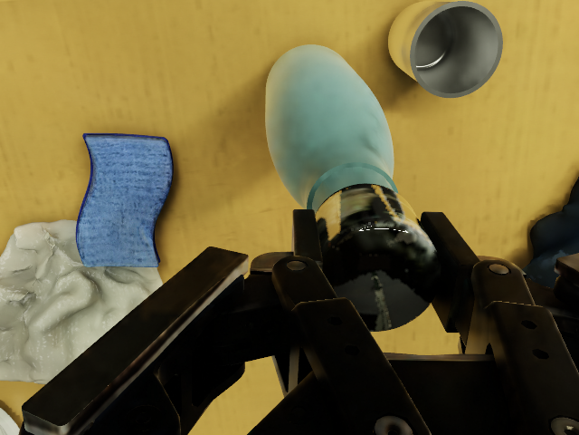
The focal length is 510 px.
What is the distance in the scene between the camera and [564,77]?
411 millimetres

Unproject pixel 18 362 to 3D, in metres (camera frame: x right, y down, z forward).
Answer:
(-0.237, 0.127, 0.449)

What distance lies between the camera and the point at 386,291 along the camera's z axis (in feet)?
0.48

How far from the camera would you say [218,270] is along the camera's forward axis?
11.5 cm

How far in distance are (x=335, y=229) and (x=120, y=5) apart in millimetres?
313

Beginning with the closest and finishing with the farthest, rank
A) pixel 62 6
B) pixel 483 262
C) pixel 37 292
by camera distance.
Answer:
pixel 483 262 < pixel 62 6 < pixel 37 292

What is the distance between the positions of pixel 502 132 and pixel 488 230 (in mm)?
91

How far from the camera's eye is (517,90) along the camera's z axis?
16.31 inches

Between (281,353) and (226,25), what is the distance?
0.32 metres

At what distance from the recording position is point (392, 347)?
1.701 ft

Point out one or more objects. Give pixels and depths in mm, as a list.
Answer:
- metal cup (430, 35): 391 mm

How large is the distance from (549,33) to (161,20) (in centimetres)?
29.7

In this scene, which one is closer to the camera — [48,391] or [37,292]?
[48,391]

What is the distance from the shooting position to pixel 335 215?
0.16 metres

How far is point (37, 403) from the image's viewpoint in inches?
3.00

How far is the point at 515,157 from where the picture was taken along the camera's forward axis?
438mm

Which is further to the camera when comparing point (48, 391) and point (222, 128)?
point (222, 128)

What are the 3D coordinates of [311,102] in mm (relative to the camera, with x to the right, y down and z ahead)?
(10, -54, 240)
